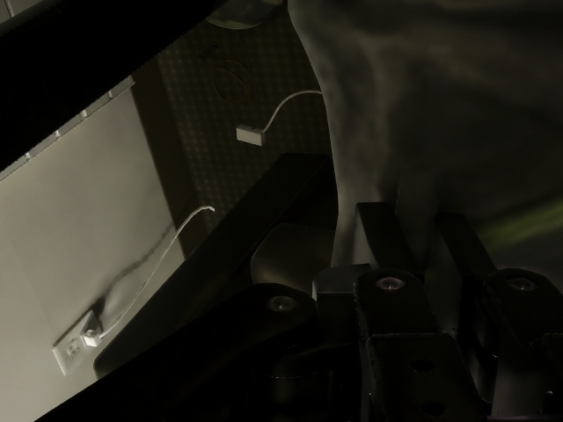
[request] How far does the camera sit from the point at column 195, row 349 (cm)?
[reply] It's roughly 10.7 cm from the lens.
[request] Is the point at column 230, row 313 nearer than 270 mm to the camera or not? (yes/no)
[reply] Yes.
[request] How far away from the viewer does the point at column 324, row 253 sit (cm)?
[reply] About 117.6 cm.
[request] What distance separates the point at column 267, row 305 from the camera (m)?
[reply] About 0.120 m.
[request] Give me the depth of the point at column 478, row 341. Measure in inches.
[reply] Close to 5.4 in.
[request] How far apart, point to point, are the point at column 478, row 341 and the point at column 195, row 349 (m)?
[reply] Somewhere around 0.055 m.
